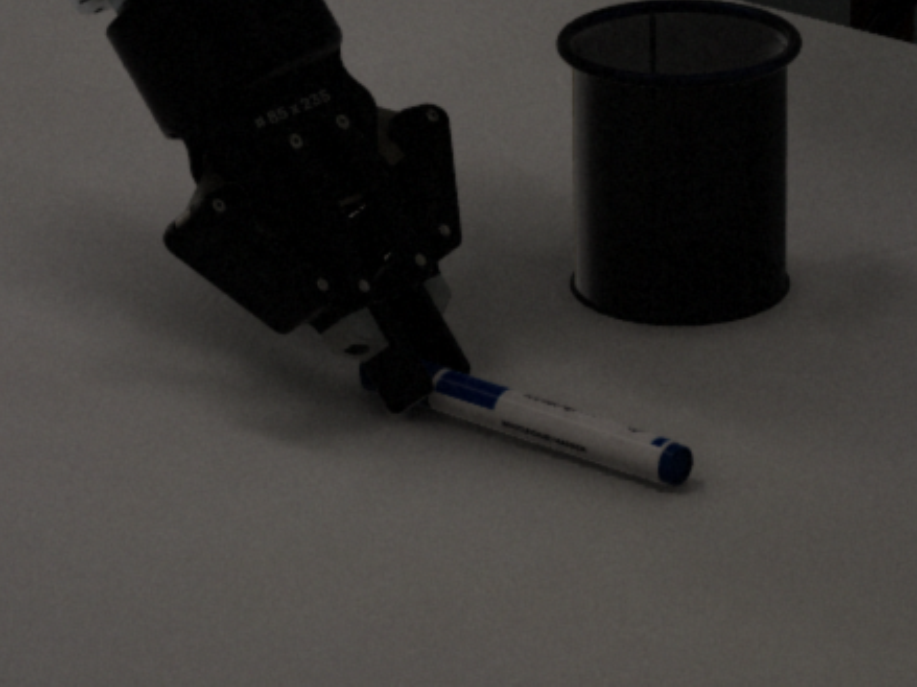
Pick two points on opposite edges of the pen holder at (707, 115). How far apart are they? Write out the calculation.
Actual span ≈ 8.0 cm
Edge pixels: (572, 161), (787, 161)
Span in pixels = 787 - 572 = 215 px
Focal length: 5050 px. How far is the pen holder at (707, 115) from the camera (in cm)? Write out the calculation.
Distance = focal length × actual span / span in pixels = 5050 × 8.0 / 215 = 187.9 cm
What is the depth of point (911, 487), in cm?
174.1
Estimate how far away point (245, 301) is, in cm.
179.6
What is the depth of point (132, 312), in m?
1.912
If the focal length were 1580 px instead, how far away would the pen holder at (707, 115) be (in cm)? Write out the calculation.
Distance = focal length × actual span / span in pixels = 1580 × 8.0 / 215 = 58.8 cm
